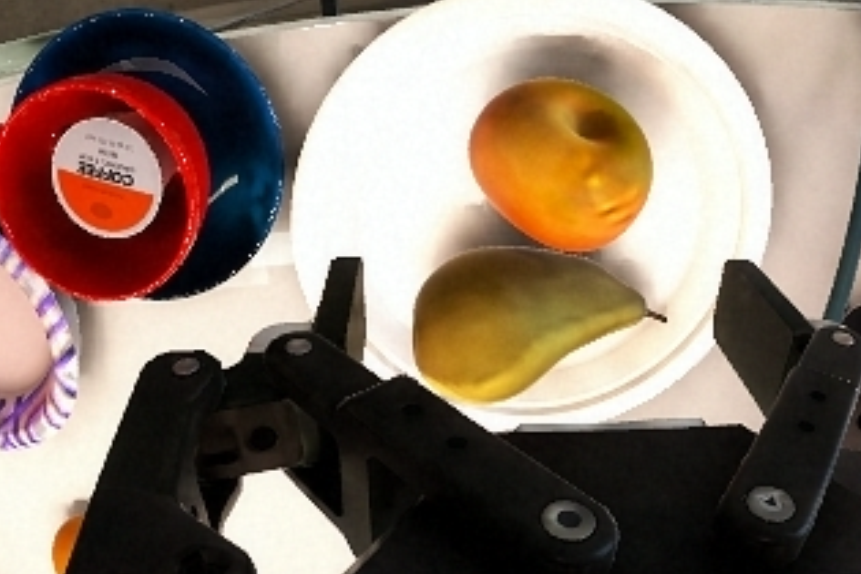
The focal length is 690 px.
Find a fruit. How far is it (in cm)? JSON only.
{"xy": [589, 181], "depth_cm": 24.0}
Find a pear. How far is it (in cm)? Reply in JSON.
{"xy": [523, 304], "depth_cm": 28.2}
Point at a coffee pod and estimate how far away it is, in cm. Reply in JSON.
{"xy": [86, 165], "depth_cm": 24.7}
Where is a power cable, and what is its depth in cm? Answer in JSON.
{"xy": [835, 304], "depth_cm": 25.5}
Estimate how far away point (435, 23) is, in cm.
26.2
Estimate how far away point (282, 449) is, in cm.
11.4
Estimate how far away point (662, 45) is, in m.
0.266
